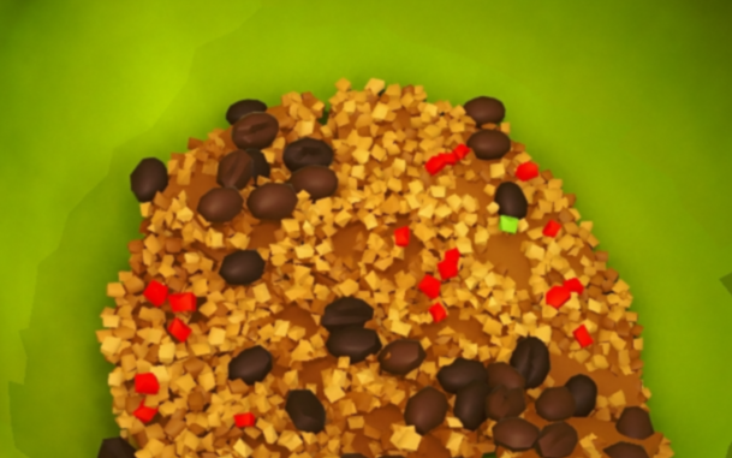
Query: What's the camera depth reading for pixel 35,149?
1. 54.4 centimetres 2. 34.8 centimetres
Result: 2
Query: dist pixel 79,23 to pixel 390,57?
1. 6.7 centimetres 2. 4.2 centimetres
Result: 1
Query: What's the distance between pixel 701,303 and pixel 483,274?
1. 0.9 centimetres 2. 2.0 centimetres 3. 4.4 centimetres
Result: 3
